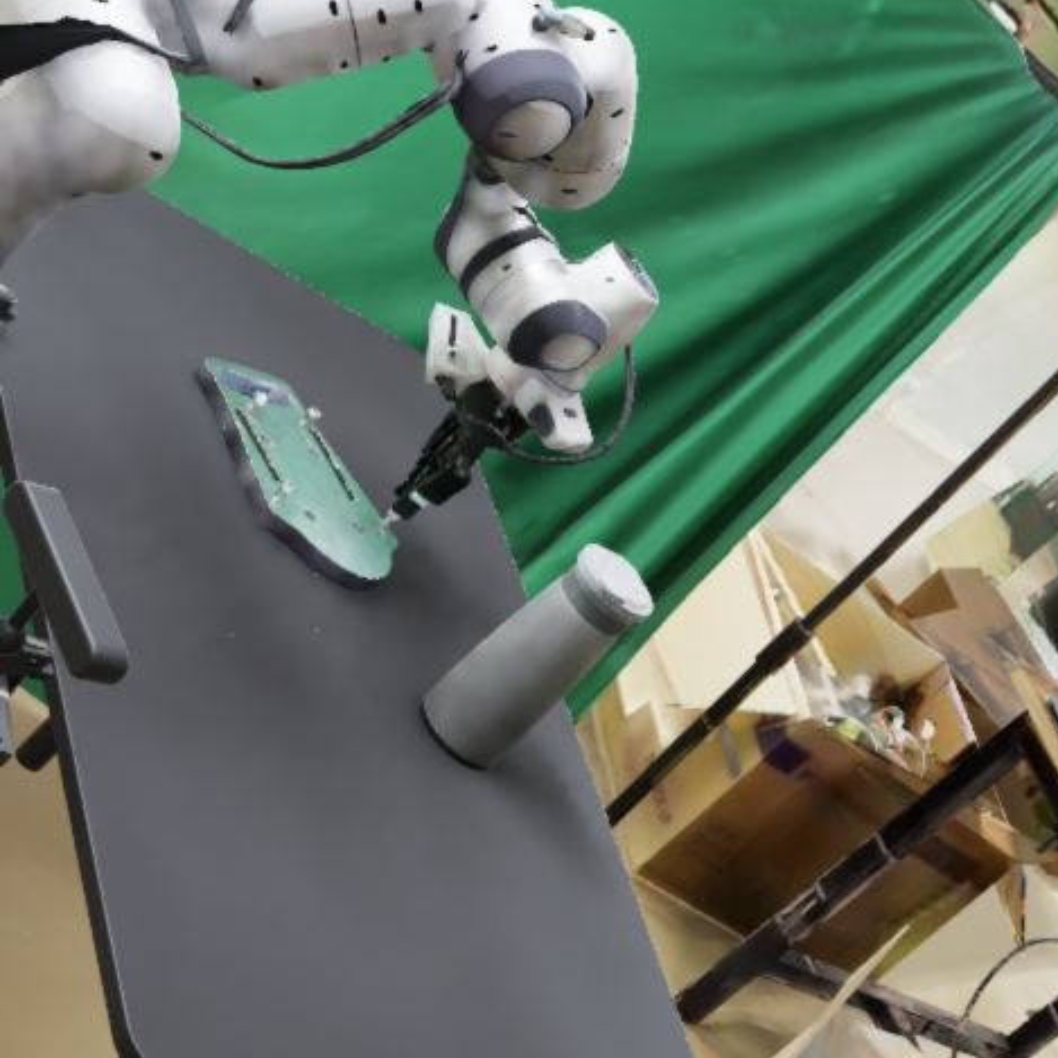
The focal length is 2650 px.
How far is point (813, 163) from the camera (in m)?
2.993
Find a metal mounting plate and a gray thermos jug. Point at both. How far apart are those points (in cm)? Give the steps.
Metal mounting plate: at (339, 510), depth ~ 264.5 cm
Gray thermos jug: at (472, 704), depth ~ 251.1 cm
Offset across the image ~ 25.1 cm
Depth offset = 264.5 - 251.1 = 13.4 cm
Straight-line distance = sqrt(offset across the image**2 + depth offset**2) = sqrt(25.1**2 + 13.4**2) = 28.5 cm
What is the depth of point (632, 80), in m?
2.215
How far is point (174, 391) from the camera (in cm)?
259.2
